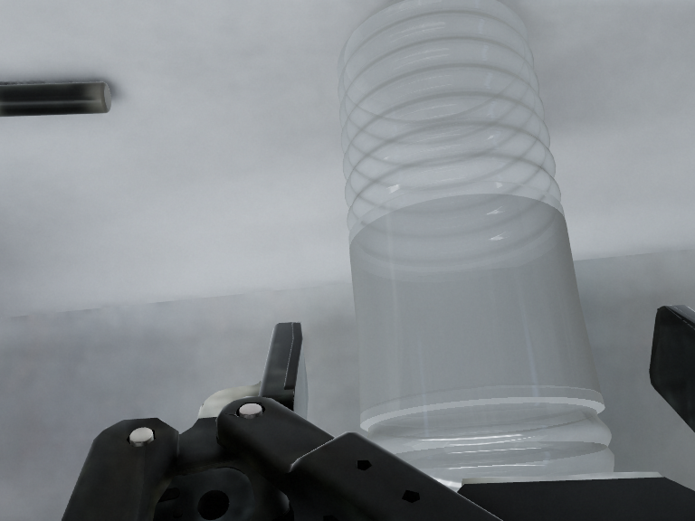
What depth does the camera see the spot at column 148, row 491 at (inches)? 3.8 inches
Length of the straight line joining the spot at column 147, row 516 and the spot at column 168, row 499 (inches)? 0.6 inches
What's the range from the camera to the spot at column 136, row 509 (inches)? 3.6 inches
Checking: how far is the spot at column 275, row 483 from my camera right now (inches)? 4.0 inches
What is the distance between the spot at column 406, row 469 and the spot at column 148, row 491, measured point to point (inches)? 1.5 inches
